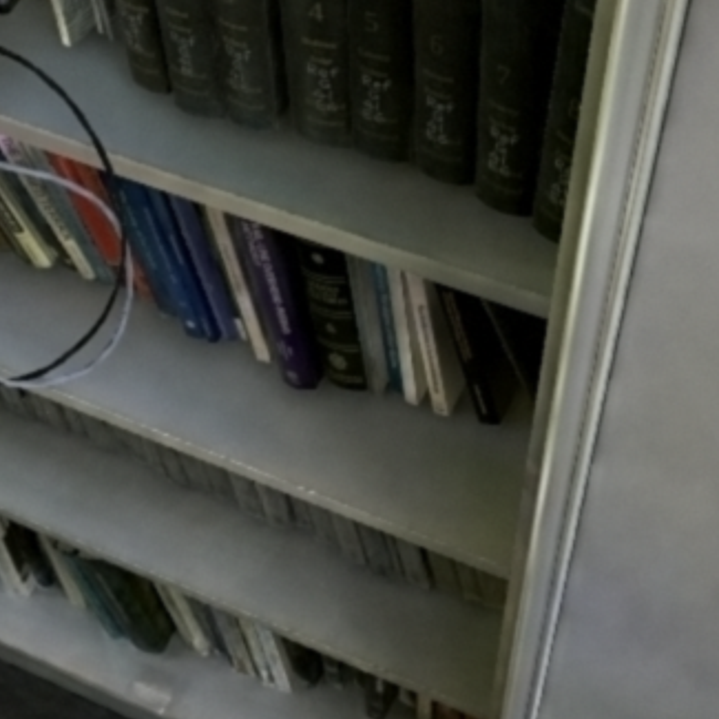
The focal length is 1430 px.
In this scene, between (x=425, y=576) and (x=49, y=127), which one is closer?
(x=49, y=127)

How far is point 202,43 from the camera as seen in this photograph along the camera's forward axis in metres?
1.061

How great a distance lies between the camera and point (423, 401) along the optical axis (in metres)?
1.435

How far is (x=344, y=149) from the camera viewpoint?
1.100 metres

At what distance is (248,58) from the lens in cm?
105.2

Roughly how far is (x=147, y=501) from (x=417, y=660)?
0.390 meters

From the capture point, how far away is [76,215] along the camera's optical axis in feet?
4.771

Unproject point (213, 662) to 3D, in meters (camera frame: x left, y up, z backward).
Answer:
(0.209, -0.433, -2.051)

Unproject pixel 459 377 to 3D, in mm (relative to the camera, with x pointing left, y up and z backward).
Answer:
(-99, -18, -1420)

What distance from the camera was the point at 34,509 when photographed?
1757 mm

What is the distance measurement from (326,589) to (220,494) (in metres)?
0.183

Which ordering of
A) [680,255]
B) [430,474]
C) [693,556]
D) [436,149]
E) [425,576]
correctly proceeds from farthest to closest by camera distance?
1. [425,576]
2. [430,474]
3. [436,149]
4. [693,556]
5. [680,255]

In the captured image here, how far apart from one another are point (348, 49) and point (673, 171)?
15.29 inches

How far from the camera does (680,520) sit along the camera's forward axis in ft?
2.976

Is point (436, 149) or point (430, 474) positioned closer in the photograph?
point (436, 149)

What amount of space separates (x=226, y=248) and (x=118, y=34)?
243mm

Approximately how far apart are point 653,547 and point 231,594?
2.728 ft

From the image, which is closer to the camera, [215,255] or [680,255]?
[680,255]

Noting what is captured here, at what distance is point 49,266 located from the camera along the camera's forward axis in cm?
153.8

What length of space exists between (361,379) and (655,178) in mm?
742

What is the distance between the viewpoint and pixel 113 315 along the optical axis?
150.9cm

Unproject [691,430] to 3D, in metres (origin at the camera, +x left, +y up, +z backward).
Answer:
(-0.193, -0.041, -0.834)

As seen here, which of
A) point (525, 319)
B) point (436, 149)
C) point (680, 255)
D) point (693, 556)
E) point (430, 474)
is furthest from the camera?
point (430, 474)
